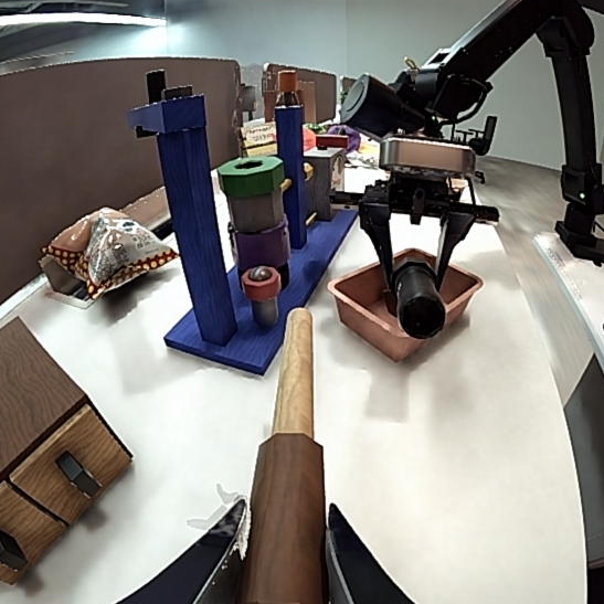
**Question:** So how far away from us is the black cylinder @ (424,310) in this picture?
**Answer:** 25.3 cm

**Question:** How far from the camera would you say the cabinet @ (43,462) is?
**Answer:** 14.2 cm

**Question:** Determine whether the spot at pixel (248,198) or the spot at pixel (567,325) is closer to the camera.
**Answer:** The spot at pixel (248,198)

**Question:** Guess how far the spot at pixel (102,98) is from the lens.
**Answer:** 44.4 cm

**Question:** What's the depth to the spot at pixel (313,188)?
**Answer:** 50.1 cm

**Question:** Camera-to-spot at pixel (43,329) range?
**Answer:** 34.6 cm

